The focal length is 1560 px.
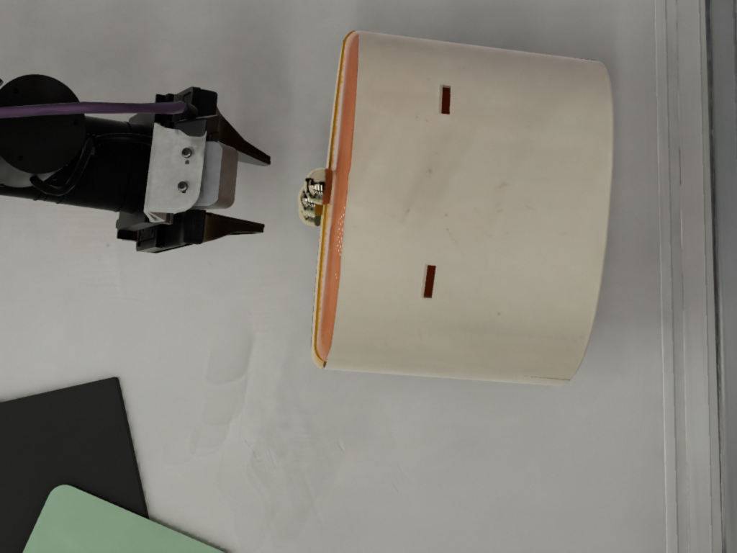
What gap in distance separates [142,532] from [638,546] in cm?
38.2

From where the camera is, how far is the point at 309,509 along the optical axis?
1.197m

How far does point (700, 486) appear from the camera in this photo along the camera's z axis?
1.215 meters

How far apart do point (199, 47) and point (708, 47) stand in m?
0.406

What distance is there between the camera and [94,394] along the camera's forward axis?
1190 mm

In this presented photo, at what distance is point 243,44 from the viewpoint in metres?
1.220

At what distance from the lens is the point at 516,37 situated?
1234 mm

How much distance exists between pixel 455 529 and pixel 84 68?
0.458 m

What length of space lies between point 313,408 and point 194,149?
0.352 meters

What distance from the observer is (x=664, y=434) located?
3.984 feet

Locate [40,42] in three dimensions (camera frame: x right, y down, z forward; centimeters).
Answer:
(-25.5, -18.2, 121.1)

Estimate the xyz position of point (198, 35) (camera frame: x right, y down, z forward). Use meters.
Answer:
(-0.133, -0.188, 1.219)

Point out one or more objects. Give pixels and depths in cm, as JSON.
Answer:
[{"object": "white storage box", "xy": [511, 134], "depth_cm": 97.2}]

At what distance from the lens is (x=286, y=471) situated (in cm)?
119.8

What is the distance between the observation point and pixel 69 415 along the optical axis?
3.893ft
